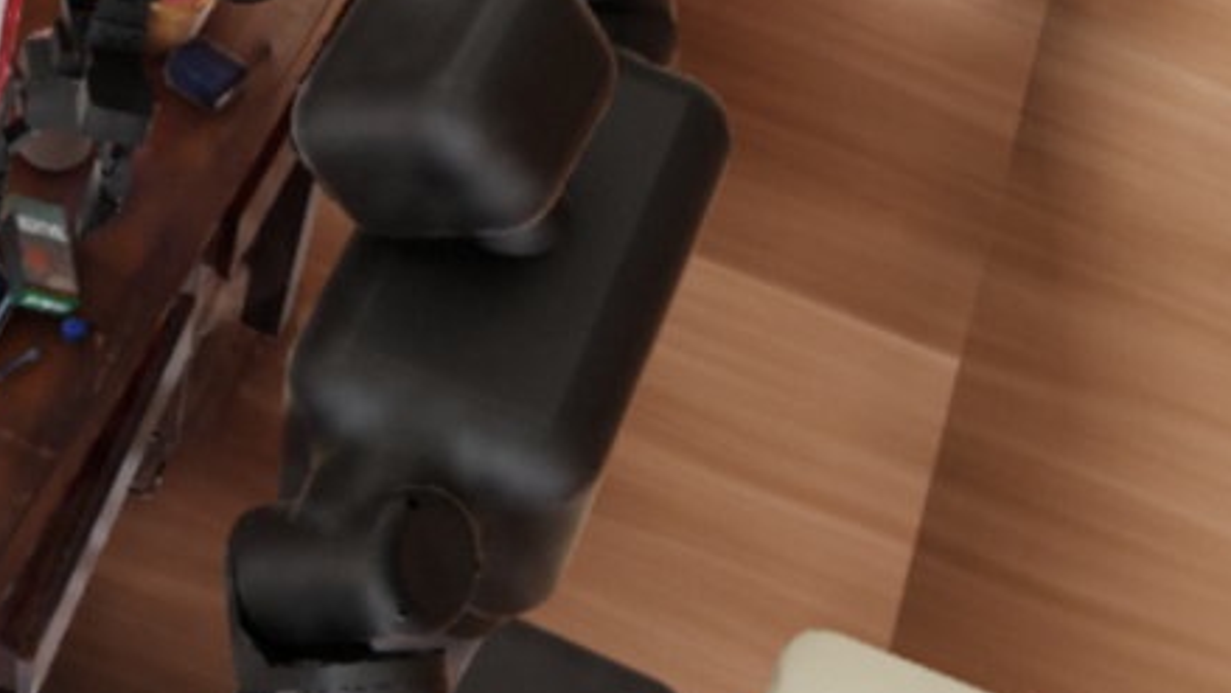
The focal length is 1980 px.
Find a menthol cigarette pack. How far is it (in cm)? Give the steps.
Pixel: (49, 267)
Opposite edges: (29, 199), (46, 311)
Apparent span = sqrt((46 - 29)^2 + (311 - 199)^2) = 113 px
Actual span: about 9.7 cm
Distance from the camera = focal length * actual span / apparent span = 1980 * 9.7 / 113 = 170.0 cm
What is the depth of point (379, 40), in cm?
110.5
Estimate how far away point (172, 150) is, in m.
1.733
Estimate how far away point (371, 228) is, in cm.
115.7
